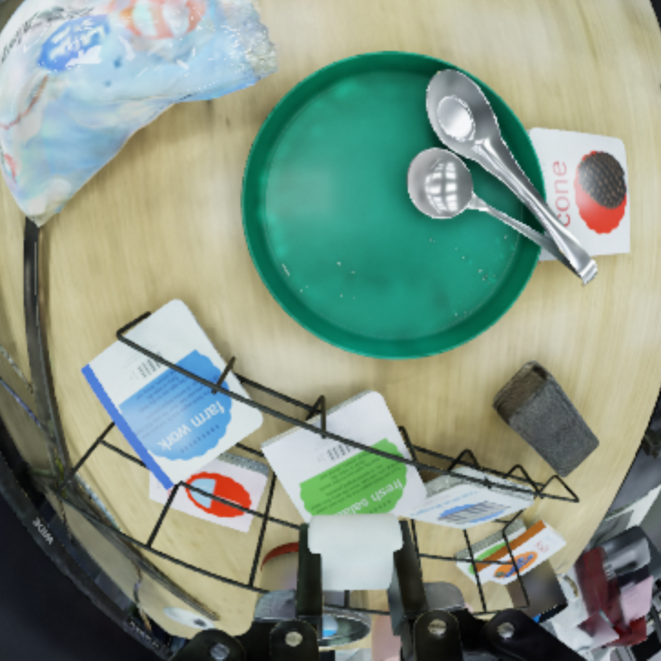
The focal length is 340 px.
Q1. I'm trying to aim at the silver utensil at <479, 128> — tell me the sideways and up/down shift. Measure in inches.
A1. 3.4 to the right and 6.5 up

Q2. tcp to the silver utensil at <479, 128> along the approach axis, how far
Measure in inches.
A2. 4.9

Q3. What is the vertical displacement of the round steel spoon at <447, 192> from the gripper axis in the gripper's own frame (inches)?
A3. 4.8 up

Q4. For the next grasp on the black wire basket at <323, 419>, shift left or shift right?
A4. left

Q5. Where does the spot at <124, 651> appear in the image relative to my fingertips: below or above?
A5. below

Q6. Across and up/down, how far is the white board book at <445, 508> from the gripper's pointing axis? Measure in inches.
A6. 3.5 to the right and 4.5 down

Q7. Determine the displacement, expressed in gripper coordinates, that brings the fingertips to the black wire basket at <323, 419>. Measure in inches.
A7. 0.4 to the left, 0.6 down and 3.9 forward

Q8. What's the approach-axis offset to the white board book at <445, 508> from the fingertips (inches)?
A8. 4.1

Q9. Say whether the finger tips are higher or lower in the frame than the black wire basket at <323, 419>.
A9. lower

